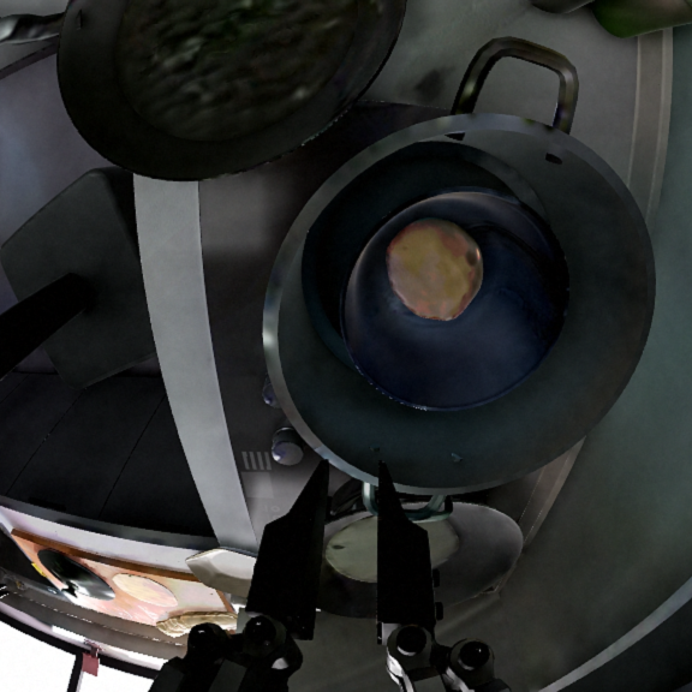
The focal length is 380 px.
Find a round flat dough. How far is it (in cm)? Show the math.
Position in the image: (451, 272)
Edges: (401, 301), (468, 234)
Apparent size = √((468 - 401)² + (301 - 234)²) = 95 px
Physical size ≈ 8.0 cm
Depth = focal length · physical size / apparent size = 380 · 8.0 / 95 = 32.0 cm
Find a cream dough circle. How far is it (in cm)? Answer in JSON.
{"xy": [125, 580], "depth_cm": 64.1}
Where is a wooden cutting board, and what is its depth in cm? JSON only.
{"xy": [133, 609], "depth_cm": 73.6}
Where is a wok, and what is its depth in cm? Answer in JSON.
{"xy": [377, 31], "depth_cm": 24.6}
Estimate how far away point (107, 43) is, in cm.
21.7
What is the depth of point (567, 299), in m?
0.258
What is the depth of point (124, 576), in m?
0.629
